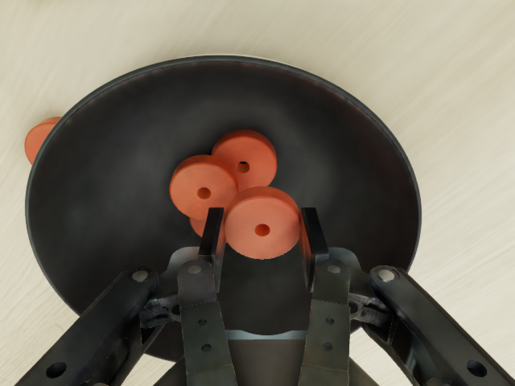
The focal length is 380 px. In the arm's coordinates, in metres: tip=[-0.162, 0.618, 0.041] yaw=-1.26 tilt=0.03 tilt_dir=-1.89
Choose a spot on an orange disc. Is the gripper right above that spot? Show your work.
Orange disc: at (259, 174)
Where the gripper would land: (260, 186)
Gap right in the image ≈ -0.001 m
Gap up in the image ≈ 0.008 m
Image right, in the arm's axes = (cos(yaw), sin(yaw)) = (cos(-1.26), sin(-1.26)) = (0.306, -0.952)
Image up, in the arm's axes = (-sin(yaw), cos(yaw)) = (0.952, 0.306)
Move = gap right * image right + gap up * image up = -0.001 * (0.306, -0.952) + 0.008 * (0.952, 0.306) = (0.007, 0.003) m
Target = tip + move = (-0.162, 0.618) + (0.007, 0.003) = (-0.155, 0.621) m
Length of the move = sqrt(0.007^2 + 0.003^2) = 0.008 m
Lined up (within 0.02 m)? 0.008 < 0.02, so yes
